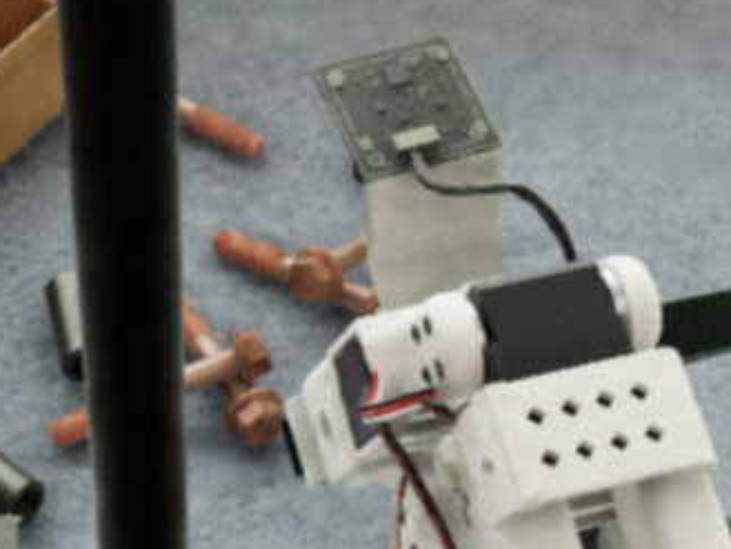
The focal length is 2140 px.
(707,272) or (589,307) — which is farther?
(707,272)

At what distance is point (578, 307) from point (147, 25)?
272 mm

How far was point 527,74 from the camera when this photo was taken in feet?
2.718

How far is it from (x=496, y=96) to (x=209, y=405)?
189mm

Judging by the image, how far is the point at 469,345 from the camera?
47.2 centimetres

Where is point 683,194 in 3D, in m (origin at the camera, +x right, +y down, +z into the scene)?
(0.117, -0.029, 0.786)

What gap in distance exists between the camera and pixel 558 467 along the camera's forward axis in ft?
1.505

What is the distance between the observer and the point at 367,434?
0.518 metres

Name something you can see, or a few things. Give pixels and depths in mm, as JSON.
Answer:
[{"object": "copper bolt", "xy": [218, 367], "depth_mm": 688}]

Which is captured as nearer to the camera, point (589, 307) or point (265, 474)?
point (589, 307)

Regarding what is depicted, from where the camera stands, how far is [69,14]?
0.217m

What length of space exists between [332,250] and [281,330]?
43mm

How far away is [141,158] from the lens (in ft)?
0.753

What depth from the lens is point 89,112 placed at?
0.225 meters

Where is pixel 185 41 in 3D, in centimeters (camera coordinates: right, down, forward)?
(-7.0, -9.0, 83.2)

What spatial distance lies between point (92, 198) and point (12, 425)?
0.471 m

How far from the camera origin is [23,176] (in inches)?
30.52
